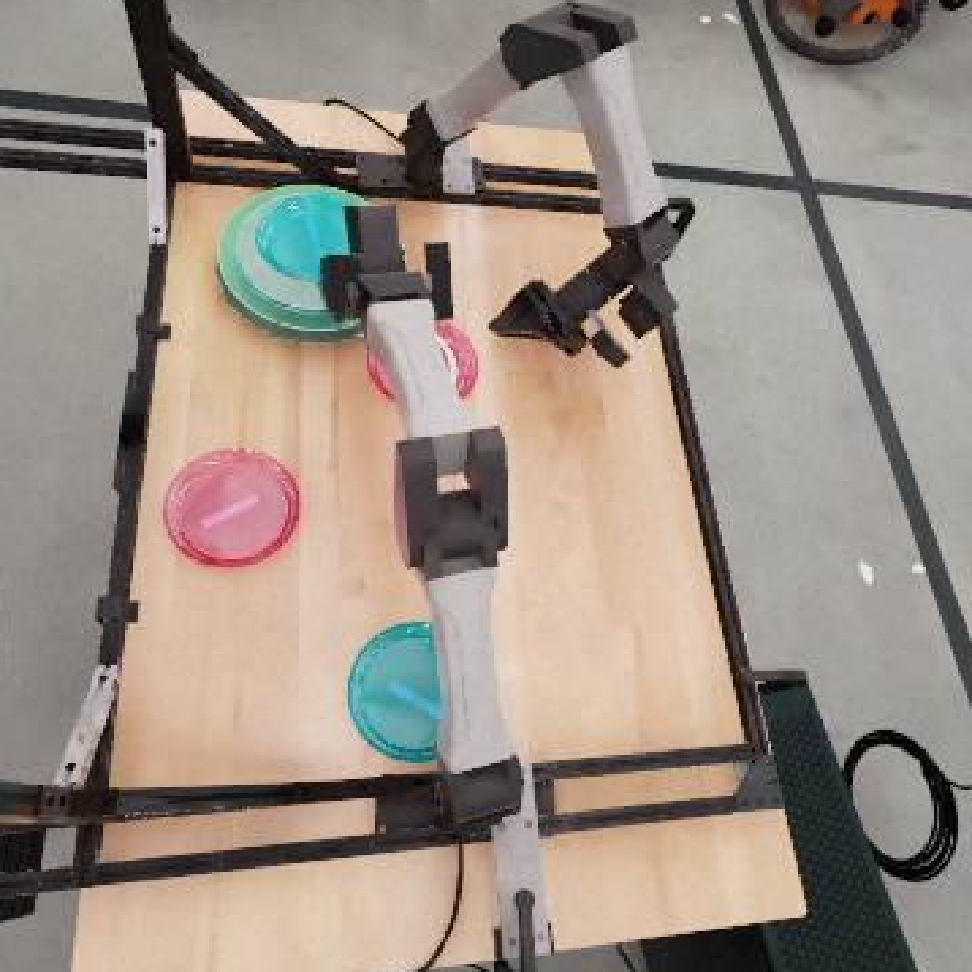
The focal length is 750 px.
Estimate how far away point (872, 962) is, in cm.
109.6
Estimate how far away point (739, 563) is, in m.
1.979
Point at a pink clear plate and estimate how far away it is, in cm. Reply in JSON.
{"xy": [213, 517], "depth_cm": 90.9}
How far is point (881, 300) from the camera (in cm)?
250.7
